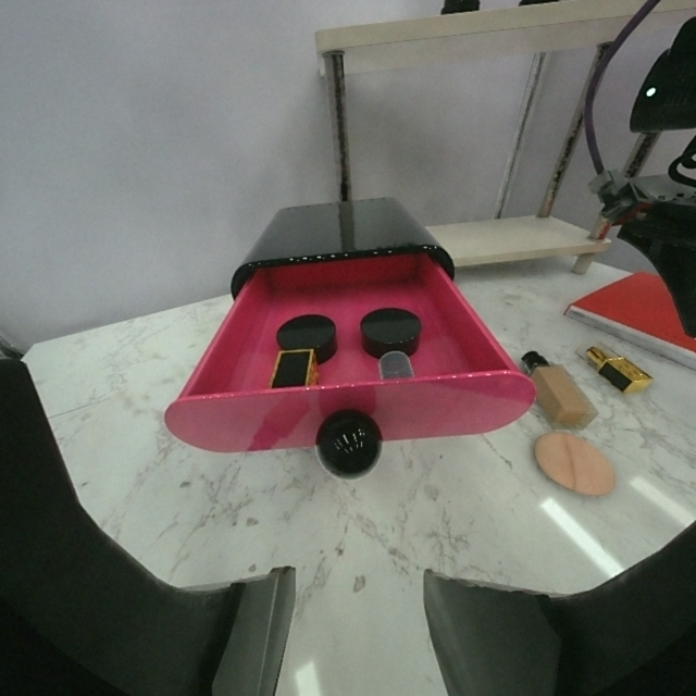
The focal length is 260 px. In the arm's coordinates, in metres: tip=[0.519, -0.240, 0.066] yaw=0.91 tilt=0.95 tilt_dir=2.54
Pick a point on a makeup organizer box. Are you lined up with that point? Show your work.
Makeup organizer box: at (468, 387)
Spot straight below the gripper: (367, 603)
Gap right in the image ≈ 0.054 m
Gap up in the image ≈ 0.056 m
Image right, in the arm's axes = (cos(yaw), sin(yaw)) = (cos(0.91), sin(0.91)) = (0.614, 0.790)
Image up, in the arm's axes = (-sin(yaw), cos(yaw)) = (-0.790, 0.614)
Move = gap right · image right + gap up · image up = 0.054 · (0.614, 0.790) + 0.056 · (-0.790, 0.614) = (-0.011, 0.077) m
New position = tip + move = (0.519, -0.240) + (-0.011, 0.077) = (0.508, -0.163) m
Length of the move = √((-0.011)² + 0.077²) = 0.078 m
Lined up (within 0.02 m)? 0.078 ≥ 0.02, so no
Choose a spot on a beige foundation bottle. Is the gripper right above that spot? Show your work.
Beige foundation bottle: at (571, 415)
Spot straight below the gripper: (367, 603)
Gap right in the image ≈ 0.212 m
Gap up in the image ≈ 0.130 m
Image right, in the arm's axes = (cos(yaw), sin(yaw)) = (cos(0.91), sin(0.91)) = (0.614, 0.790)
Image up, in the arm's axes = (-sin(yaw), cos(yaw)) = (-0.790, 0.614)
Move = gap right · image right + gap up · image up = 0.212 · (0.614, 0.790) + 0.130 · (-0.790, 0.614) = (0.027, 0.247) m
New position = tip + move = (0.519, -0.240) + (0.027, 0.247) = (0.546, 0.007) m
Length of the move = √(0.027² + 0.247²) = 0.248 m
Lined up (within 0.02 m)? 0.248 ≥ 0.02, so no
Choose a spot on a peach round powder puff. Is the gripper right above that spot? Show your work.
Peach round powder puff: at (552, 451)
Spot straight below the gripper: (367, 603)
Gap right in the image ≈ 0.185 m
Gap up in the image ≈ 0.103 m
Image right, in the arm's axes = (cos(yaw), sin(yaw)) = (cos(0.91), sin(0.91)) = (0.614, 0.790)
Image up, in the arm's axes = (-sin(yaw), cos(yaw)) = (-0.790, 0.614)
Move = gap right · image right + gap up · image up = 0.185 · (0.614, 0.790) + 0.103 · (-0.790, 0.614) = (0.032, 0.209) m
New position = tip + move = (0.519, -0.240) + (0.032, 0.209) = (0.551, -0.031) m
Length of the move = √(0.032² + 0.209²) = 0.211 m
Lined up (within 0.02 m)? 0.211 ≥ 0.02, so no
